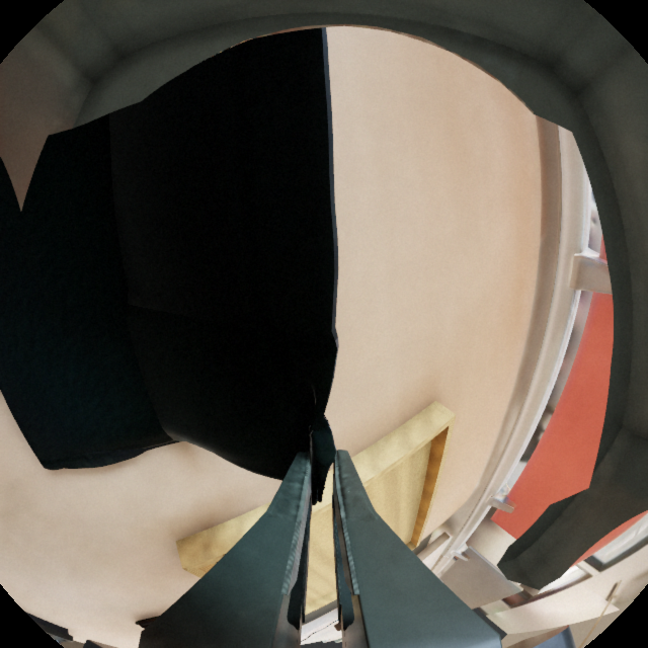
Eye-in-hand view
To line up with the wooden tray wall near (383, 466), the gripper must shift right.
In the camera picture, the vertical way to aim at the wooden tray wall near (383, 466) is down.
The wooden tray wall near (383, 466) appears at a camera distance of 195 mm.
